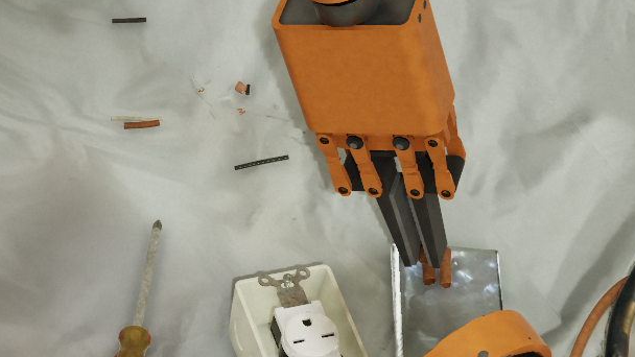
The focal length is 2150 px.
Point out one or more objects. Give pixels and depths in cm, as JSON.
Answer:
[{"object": "white electrical outlet", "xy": [295, 337], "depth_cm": 124.5}]

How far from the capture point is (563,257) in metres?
1.390

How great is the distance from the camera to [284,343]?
1.246 metres

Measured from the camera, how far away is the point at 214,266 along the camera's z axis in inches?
52.74

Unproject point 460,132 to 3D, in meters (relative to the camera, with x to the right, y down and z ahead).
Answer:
(0.096, -0.031, 1.444)

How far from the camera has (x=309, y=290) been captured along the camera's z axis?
130.4cm

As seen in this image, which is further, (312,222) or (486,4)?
(486,4)

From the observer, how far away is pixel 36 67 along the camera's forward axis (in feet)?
4.655

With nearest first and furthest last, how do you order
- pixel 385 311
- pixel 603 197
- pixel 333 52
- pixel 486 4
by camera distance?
1. pixel 333 52
2. pixel 385 311
3. pixel 603 197
4. pixel 486 4

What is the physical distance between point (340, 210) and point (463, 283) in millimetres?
94

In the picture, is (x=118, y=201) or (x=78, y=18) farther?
(x=78, y=18)

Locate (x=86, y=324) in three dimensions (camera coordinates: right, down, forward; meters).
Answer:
(-0.140, 0.088, 1.297)

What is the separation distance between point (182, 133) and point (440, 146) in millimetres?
240

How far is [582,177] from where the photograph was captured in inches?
56.52

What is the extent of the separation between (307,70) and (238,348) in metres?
0.189

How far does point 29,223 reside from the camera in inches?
52.64

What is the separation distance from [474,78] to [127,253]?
290 millimetres

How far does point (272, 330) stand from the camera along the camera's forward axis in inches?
50.09
